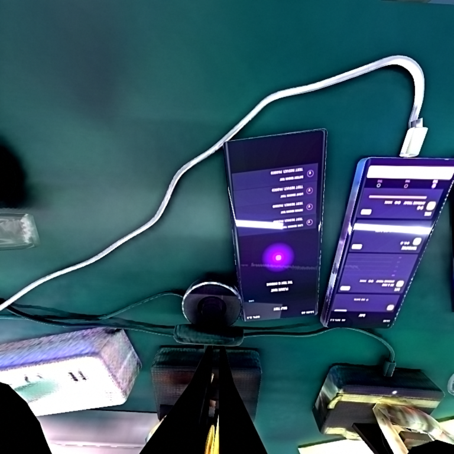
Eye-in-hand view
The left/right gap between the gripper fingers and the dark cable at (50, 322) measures 7 inches to the left.
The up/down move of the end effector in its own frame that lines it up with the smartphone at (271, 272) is 2 inches up.
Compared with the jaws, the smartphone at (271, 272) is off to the right.
